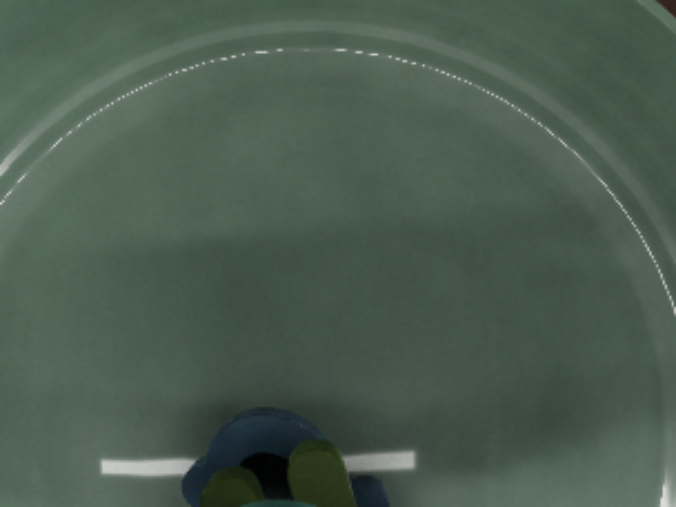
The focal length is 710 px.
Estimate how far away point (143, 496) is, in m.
0.126
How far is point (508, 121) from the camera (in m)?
0.127
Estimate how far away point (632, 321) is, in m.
0.128
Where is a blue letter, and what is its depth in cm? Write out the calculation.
Pixel: (259, 434)
Opposite edges: (182, 485), (299, 415)
Size in the image = √((299 - 182)² + (485 - 415)²) = 136 px
Physical size ≈ 2.3 cm
Distance = focal length · physical size / size in the image = 710 · 2.3 / 136 = 12.0 cm
